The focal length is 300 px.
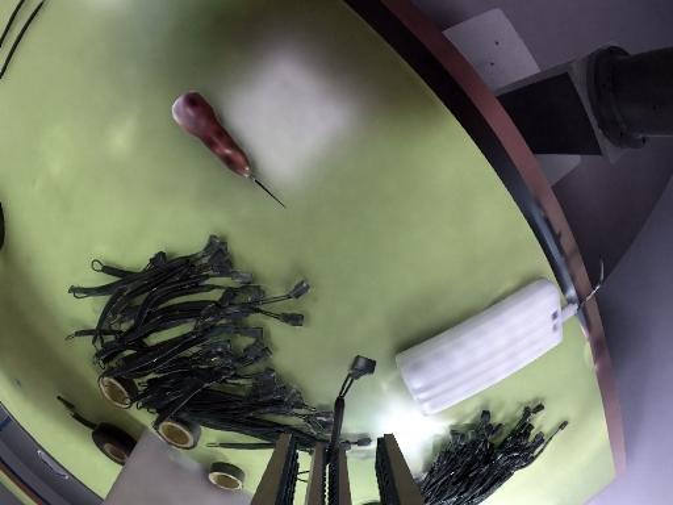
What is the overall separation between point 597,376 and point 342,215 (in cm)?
41.1

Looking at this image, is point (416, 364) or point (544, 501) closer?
point (416, 364)

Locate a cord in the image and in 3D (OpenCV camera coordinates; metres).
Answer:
[360,366], at (0.010, 0.045, 0.113)

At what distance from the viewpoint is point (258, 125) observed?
0.189 m

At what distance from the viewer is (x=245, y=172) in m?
0.187

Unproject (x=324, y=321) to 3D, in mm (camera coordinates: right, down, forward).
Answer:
(-10, 54, 230)

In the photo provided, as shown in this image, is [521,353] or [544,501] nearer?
[521,353]

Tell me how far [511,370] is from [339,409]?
17.2 cm

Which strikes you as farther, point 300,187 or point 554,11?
point 554,11

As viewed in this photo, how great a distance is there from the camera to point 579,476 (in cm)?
36.9

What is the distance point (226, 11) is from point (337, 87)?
10.9 cm

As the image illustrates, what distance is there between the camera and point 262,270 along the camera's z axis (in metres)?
0.218

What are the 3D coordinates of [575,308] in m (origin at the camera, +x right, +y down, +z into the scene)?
(0.227, 0.053, 0.217)

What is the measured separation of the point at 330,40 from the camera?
0.566ft

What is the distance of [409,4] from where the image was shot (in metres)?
0.165

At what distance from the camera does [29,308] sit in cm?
22.7

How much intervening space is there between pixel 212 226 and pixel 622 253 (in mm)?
1774

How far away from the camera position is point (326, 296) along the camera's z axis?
22.4cm

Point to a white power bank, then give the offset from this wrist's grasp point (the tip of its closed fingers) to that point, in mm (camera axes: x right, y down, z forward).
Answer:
[484,341], offset (115, -19, 97)
